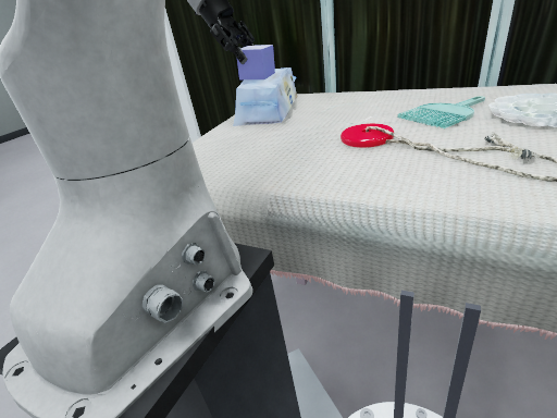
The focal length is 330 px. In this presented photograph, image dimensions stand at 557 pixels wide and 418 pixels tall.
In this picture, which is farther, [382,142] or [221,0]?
[221,0]

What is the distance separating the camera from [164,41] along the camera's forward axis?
0.238 meters

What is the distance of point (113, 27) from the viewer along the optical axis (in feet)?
0.641

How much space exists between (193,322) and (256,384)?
16.6 cm

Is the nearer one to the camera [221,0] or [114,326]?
[114,326]

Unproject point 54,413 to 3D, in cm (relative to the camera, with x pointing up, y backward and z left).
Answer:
(-14.0, -22.6, 15.4)

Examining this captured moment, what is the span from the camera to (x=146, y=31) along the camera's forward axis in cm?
21.3

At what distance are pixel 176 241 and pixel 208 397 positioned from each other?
0.523 feet

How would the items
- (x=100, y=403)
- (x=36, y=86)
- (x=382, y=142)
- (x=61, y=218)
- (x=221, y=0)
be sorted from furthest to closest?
1. (x=221, y=0)
2. (x=382, y=142)
3. (x=61, y=218)
4. (x=100, y=403)
5. (x=36, y=86)

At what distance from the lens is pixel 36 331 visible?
22.4 centimetres

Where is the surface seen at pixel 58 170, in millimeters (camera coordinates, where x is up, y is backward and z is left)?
(27, -234, 157)

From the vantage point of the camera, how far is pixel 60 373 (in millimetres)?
228

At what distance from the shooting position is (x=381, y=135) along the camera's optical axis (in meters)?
0.591

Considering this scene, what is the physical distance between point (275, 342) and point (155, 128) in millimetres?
309

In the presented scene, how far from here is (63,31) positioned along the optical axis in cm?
18.4

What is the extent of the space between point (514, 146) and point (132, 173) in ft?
1.752

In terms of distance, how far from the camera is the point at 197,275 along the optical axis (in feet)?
0.913

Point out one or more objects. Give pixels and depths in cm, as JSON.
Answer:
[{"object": "red disc", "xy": [347, 136], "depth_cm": 61.2}, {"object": "purple cube block", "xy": [260, 62], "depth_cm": 81.6}, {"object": "flower shaped plate", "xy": [515, 110], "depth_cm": 59.6}, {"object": "green brush", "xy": [450, 118], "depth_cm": 63.3}]
